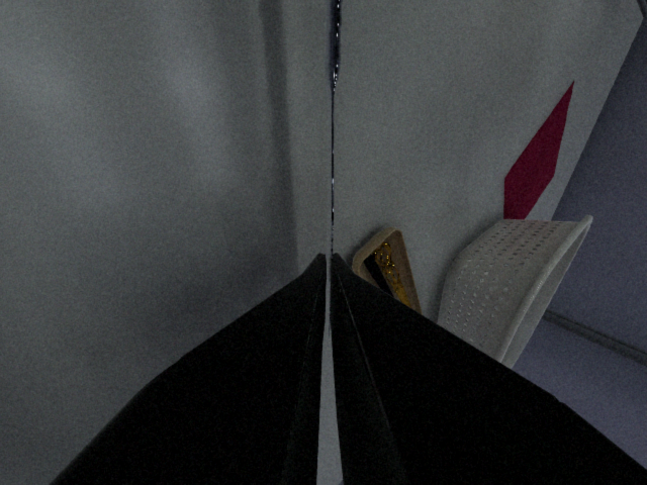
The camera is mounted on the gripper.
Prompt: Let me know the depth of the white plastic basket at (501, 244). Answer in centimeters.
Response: Approx. 26.6 centimetres

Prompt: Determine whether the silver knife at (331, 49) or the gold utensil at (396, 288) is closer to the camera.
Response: The silver knife

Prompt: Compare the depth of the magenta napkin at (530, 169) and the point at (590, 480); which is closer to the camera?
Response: The point at (590, 480)

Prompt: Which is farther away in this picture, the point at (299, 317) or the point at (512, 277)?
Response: The point at (512, 277)

